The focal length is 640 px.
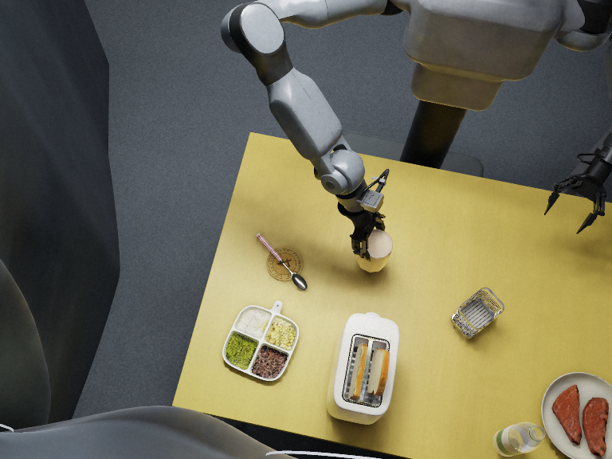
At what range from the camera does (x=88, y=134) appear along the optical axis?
2.317 metres

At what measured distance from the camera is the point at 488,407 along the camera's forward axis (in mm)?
1577

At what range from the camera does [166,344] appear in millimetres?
2366

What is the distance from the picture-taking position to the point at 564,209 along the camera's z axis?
1.805 m

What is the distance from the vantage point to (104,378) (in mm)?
2309

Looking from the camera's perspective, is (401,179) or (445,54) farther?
(401,179)

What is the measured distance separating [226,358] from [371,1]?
0.907 metres

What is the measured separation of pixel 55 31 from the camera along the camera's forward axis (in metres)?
2.071

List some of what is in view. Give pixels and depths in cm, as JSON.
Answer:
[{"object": "toast slice", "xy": [357, 382], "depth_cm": 140.6}, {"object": "clear plastic bottle", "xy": [519, 440], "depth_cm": 138.0}, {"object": "white divided tray", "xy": [274, 312], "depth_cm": 163.5}, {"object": "utensil", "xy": [298, 281], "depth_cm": 168.6}, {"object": "steak", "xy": [566, 407], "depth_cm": 156.5}]

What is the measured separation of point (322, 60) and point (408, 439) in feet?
6.196

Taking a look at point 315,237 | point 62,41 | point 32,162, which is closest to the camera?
point 32,162

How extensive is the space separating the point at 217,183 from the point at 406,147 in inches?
38.69

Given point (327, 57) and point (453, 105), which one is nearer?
point (453, 105)

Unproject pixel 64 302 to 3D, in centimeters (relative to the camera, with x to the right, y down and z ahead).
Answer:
(-70.7, 21.3, 186.4)

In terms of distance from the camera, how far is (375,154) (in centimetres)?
242.5

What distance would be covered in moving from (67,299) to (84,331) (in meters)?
0.291

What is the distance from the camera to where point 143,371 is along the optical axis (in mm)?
2323

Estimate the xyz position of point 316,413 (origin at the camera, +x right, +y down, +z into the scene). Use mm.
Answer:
(26, 450, 1557)
